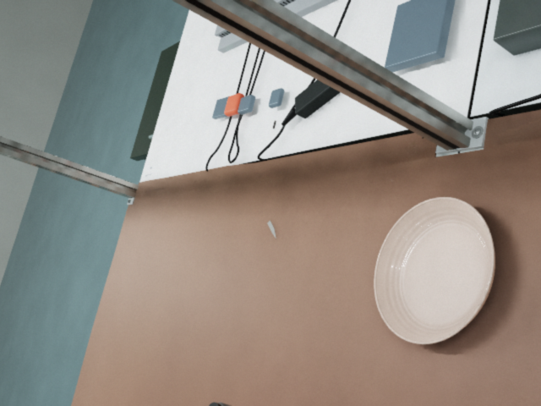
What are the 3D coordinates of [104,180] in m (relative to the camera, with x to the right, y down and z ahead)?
(-0.478, -0.064, 1.808)

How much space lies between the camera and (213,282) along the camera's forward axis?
4.347 ft

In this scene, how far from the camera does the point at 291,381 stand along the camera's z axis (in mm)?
1021

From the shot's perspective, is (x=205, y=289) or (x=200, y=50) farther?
(x=200, y=50)

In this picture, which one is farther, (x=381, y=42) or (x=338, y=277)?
(x=381, y=42)

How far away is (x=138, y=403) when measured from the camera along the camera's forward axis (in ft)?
4.692

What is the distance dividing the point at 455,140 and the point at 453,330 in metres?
0.256

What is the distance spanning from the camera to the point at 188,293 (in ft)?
4.581

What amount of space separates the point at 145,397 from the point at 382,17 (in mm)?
952

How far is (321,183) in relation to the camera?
112.2 centimetres

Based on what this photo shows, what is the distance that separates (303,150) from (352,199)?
21.8 centimetres

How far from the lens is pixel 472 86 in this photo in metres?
0.916

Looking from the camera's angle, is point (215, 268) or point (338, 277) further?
point (215, 268)

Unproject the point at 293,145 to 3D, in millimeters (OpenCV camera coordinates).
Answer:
(47, -114, 1253)

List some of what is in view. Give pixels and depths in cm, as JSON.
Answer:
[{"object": "plate", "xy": [424, 271], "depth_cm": 85.7}]

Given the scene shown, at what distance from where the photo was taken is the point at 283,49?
2.325 feet

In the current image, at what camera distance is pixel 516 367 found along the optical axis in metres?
0.711

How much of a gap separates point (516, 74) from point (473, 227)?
0.225 m
